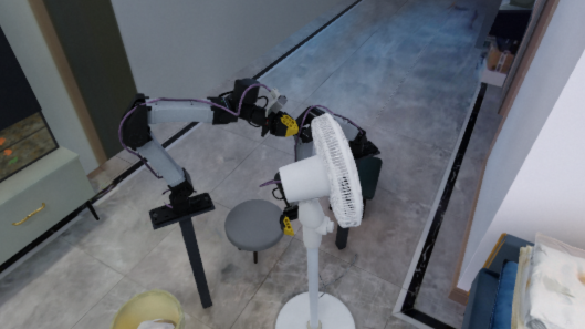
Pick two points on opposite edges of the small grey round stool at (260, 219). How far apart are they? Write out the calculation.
Physical span ≈ 27.6 cm
Edge pixels: (235, 245), (275, 205)
Apparent span = √((275 − 235)² + (245 − 205)²) = 57 px
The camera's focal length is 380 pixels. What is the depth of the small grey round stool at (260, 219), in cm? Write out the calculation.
Distance from the camera = focal length × physical span ÷ apparent span = 380 × 27.6 ÷ 57 = 184.0 cm
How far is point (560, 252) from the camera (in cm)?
116.8
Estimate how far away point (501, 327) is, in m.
1.16
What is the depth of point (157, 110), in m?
1.02
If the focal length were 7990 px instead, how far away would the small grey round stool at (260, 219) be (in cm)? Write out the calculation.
Distance from the camera = focal length × physical span ÷ apparent span = 7990 × 27.6 ÷ 57 = 3868.8 cm
